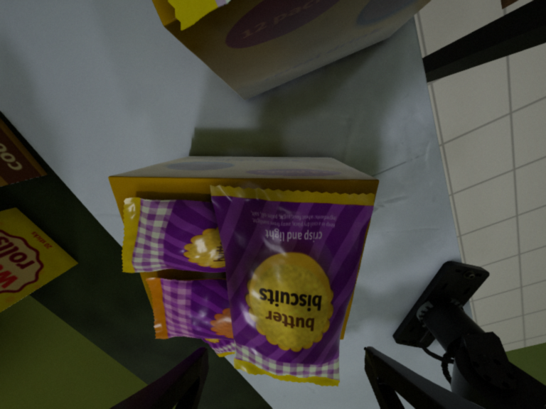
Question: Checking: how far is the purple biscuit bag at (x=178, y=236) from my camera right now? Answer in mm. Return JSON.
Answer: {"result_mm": 122}

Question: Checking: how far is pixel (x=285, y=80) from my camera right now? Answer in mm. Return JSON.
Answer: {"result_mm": 202}

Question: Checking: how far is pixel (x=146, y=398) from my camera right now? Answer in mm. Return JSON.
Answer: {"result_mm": 62}

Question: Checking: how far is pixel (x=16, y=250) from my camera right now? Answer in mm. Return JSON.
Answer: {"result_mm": 267}

